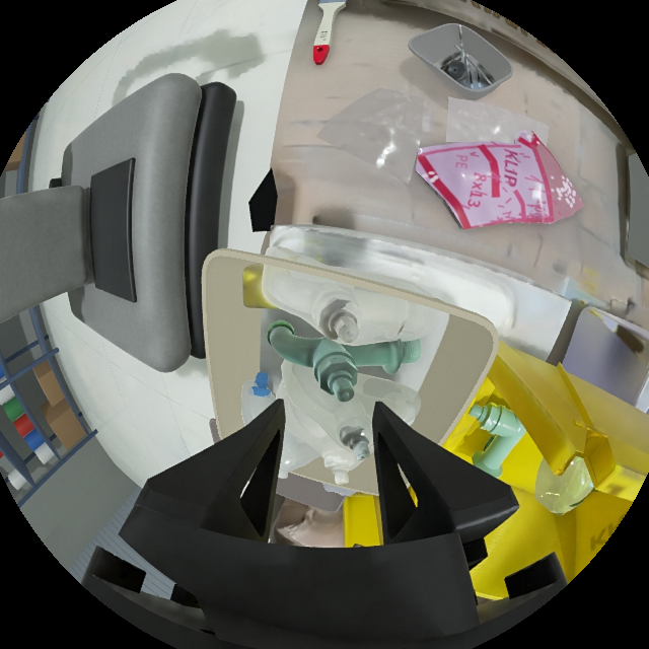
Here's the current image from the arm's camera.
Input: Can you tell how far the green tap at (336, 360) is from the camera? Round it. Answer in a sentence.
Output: Relative to the camera, the green tap at (336, 360) sits at a depth of 13 centimeters.
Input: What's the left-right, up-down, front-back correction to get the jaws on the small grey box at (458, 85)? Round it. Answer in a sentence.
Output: The move that takes the tool tip to the small grey box at (458, 85), in its own frame, is 11 centimeters to the right, 23 centimeters up and 10 centimeters forward.
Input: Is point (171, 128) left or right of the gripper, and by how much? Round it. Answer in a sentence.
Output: Relative to the jaws, the side-to-side position of point (171, 128) is 20 centimeters to the left.
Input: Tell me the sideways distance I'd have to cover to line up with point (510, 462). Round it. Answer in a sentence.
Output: For the fingers to line up with point (510, 462), the hand should shift 18 centimeters to the right.
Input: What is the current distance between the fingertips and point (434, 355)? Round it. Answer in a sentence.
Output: Point (434, 355) is located 10 centimeters from the end effector's fingertips.
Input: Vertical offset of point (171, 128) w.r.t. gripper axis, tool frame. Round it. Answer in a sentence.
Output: In the gripper's frame, point (171, 128) sits relative to its pointing line, up or down, at 23 centimeters up.
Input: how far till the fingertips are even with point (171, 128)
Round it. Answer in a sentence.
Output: Ignoring sideways offset, point (171, 128) is ahead of the fingertips along the approach axis by 18 centimeters.
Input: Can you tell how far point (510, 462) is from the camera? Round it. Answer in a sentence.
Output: From where the picture was taken, point (510, 462) is about 16 centimeters away.
